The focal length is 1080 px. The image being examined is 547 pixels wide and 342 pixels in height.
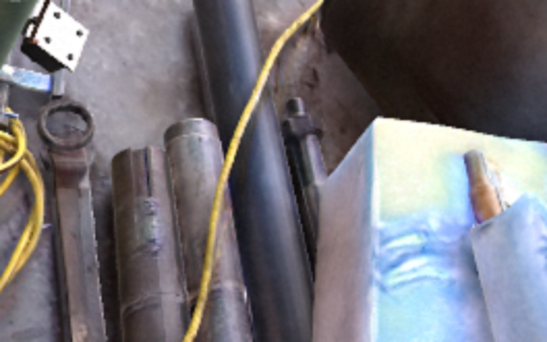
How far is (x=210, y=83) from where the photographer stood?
873 mm

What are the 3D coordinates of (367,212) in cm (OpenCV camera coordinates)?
(6.1, 2.7, 69.7)

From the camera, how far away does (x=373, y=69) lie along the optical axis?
93.6 centimetres

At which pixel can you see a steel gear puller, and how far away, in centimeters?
(9, 73), 82.9 centimeters

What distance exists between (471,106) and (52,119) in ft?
1.085

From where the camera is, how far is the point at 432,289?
0.666 m

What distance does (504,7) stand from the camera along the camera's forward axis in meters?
0.797

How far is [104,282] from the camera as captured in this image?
79.0cm

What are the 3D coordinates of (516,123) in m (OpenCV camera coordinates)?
(0.185, -0.036, 0.833)

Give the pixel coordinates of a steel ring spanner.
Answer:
(77, 241)

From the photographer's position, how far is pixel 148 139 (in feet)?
2.831

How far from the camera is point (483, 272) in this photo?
66.3 cm

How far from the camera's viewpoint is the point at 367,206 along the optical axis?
0.700 m
